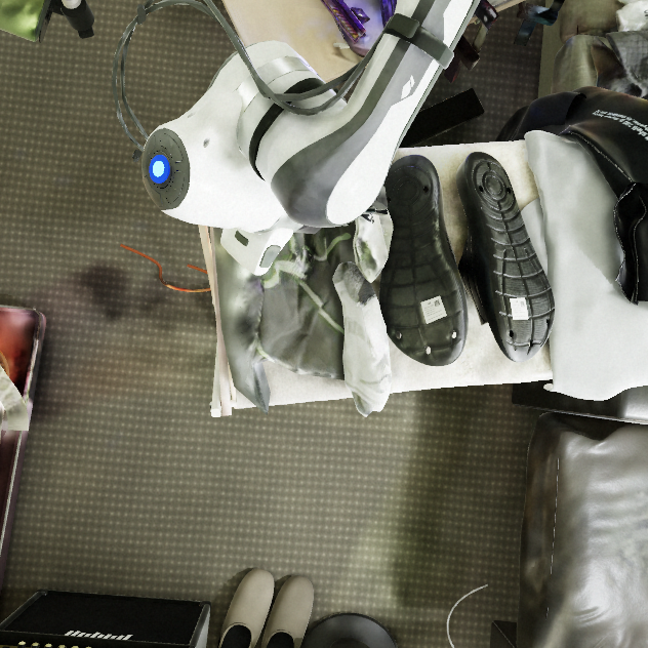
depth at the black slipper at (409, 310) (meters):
0.86
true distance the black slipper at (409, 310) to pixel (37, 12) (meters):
0.53
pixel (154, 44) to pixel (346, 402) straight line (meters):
1.24
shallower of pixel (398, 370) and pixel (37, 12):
pixel (37, 12)
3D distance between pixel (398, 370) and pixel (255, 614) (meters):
1.19
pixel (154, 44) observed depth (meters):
1.99
